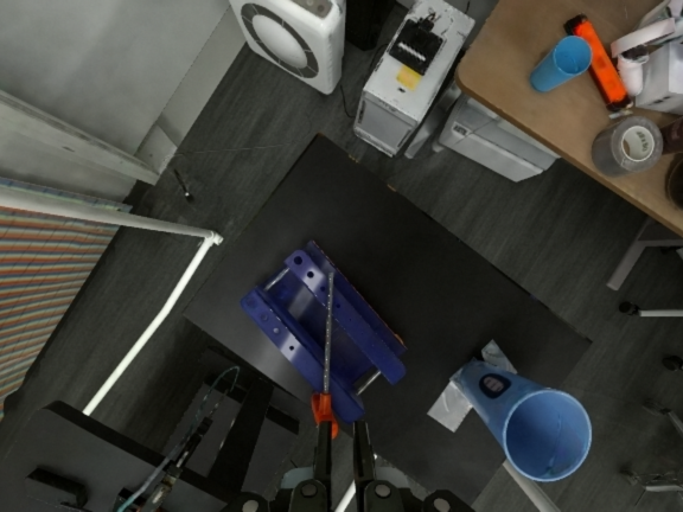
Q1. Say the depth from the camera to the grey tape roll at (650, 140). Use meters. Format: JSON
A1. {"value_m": 0.662}

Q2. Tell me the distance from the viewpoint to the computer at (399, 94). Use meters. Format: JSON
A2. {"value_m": 1.014}

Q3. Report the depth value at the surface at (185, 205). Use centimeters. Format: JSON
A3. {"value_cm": 134.5}

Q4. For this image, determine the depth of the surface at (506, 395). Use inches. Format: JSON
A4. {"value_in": 12.8}

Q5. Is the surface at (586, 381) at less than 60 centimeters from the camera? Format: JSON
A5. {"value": false}

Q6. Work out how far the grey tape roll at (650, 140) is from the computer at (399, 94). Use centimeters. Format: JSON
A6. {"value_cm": 65.6}

